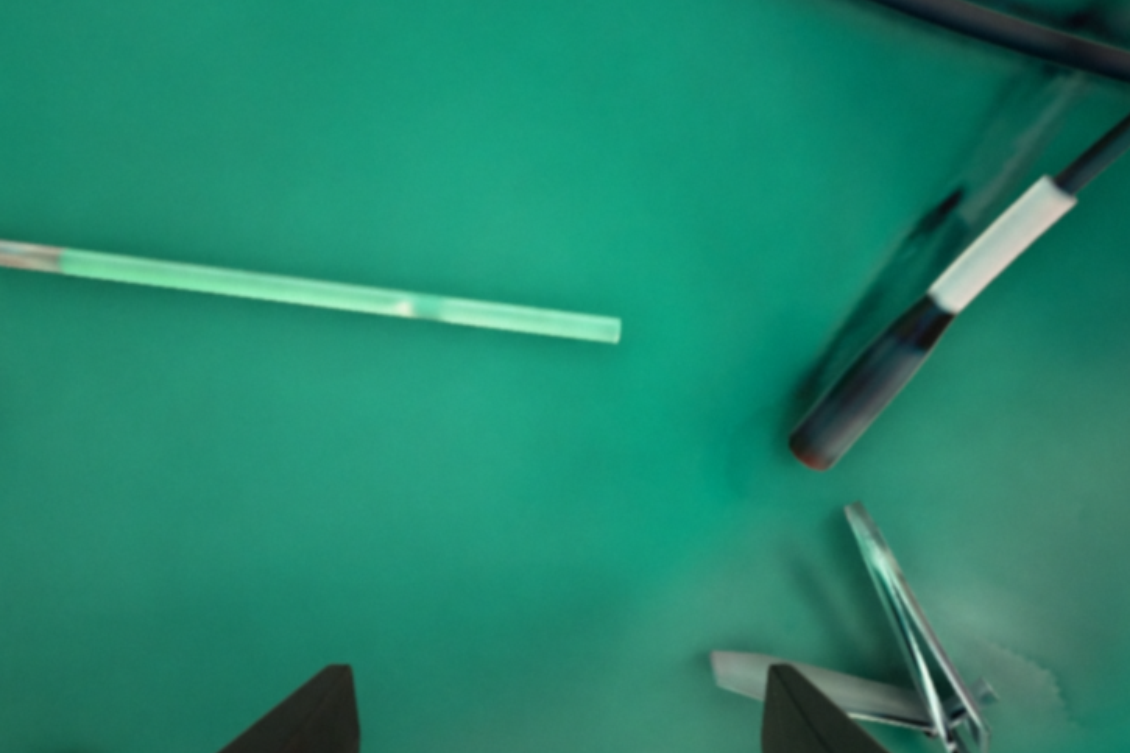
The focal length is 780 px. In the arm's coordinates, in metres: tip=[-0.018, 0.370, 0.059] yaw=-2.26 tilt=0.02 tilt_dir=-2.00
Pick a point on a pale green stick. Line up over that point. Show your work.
Pale green stick: at (16, 251)
Going straight down, the gripper lands at: (562, 538)
Error right in the image ≈ -0.079 m
Error up in the image ≈ 0.052 m
Image right, in the arm's axes = (cos(yaw), sin(yaw)) = (cos(-2.26), sin(-2.26)) = (-0.636, -0.772)
Image up, in the arm's axes = (-sin(yaw), cos(yaw)) = (0.772, -0.636)
Move = error right × image right + error up × image up = -0.079 × (-0.636, -0.772) + 0.052 × (0.772, -0.636) = (0.090, 0.028) m
New position = tip + move = (-0.018, 0.370) + (0.090, 0.028) = (0.072, 0.398) m
Distance to move = √(0.090² + 0.028²) = 0.094 m
Lined up before moving (within 0.02 m)? 0.094 ≥ 0.02, so no
